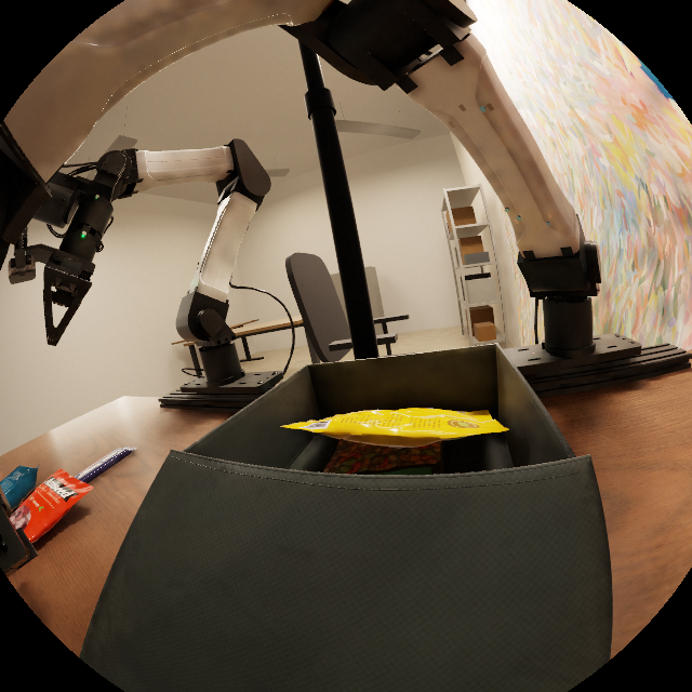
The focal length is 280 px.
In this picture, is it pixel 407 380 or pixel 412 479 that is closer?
pixel 412 479

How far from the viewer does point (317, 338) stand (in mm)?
1218

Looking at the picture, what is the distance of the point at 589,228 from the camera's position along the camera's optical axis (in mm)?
810

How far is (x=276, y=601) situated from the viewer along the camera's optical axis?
0.063 metres

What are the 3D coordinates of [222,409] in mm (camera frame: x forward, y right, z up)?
(419, -199, -102)

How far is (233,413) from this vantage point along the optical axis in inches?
16.16

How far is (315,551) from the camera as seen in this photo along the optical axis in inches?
2.99

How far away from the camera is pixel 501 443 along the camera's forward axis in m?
0.203

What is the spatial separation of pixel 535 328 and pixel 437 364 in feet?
0.672

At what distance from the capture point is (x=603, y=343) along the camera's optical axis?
0.787 ft

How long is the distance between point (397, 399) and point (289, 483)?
0.189m

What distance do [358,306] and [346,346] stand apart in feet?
2.417

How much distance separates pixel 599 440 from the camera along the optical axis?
0.157 metres

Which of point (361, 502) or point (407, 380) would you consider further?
point (407, 380)

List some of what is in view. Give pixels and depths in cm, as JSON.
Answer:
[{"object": "red candy bag", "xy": [63, 492], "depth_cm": 15.7}, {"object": "yellow snack packet", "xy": [387, 429], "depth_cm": 18.0}]

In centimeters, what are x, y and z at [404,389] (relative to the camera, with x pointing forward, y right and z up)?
(27.0, 5.7, -4.3)

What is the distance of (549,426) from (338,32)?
0.249 meters

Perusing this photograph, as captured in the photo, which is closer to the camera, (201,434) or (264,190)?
(201,434)
